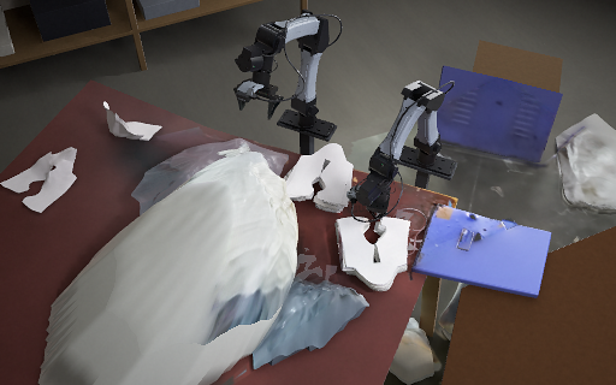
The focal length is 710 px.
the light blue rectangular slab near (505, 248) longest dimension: 0.4 m
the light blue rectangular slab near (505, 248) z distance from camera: 2.3 m
